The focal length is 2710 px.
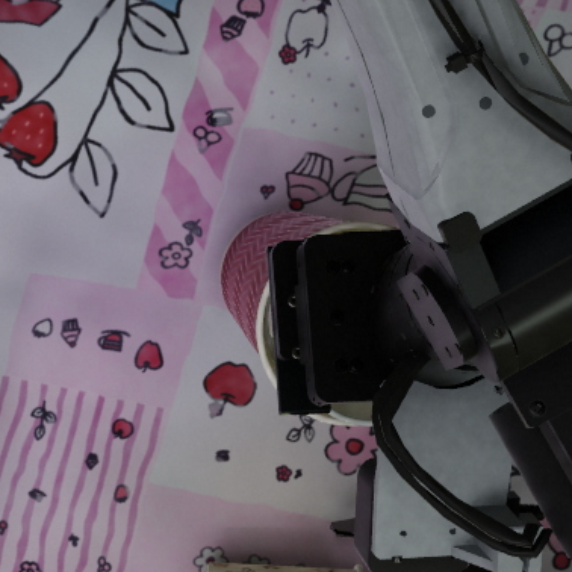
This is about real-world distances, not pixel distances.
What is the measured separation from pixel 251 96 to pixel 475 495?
28.8 centimetres

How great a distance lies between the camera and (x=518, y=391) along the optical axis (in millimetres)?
922

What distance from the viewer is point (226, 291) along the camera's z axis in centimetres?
125.1

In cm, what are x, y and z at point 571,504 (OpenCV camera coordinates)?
(10.0, 7.6, 94.6)

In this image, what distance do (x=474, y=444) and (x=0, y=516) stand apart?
1.054ft

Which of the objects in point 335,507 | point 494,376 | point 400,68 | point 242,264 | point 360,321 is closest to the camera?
point 400,68

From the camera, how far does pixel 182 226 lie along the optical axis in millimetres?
1268

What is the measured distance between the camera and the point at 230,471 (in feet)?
4.230

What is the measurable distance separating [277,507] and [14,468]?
0.127 metres

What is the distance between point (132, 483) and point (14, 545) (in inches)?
2.47

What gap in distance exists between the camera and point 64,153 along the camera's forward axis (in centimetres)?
124.4

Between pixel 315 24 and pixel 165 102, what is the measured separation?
7.8 cm

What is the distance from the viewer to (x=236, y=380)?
1287 millimetres

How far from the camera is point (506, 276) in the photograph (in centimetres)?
86.5

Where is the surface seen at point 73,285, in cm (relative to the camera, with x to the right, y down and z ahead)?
(-9.9, 0.0, 126.5)

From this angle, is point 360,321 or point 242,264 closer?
point 360,321

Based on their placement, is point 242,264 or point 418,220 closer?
point 418,220

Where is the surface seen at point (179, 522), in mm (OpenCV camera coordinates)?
(-51, 113, 1288)

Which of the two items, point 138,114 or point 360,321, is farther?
point 138,114

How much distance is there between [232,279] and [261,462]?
107mm

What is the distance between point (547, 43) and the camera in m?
1.261

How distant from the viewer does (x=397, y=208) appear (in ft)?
2.922

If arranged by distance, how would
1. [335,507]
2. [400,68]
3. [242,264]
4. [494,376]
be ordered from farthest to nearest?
[335,507] → [242,264] → [494,376] → [400,68]
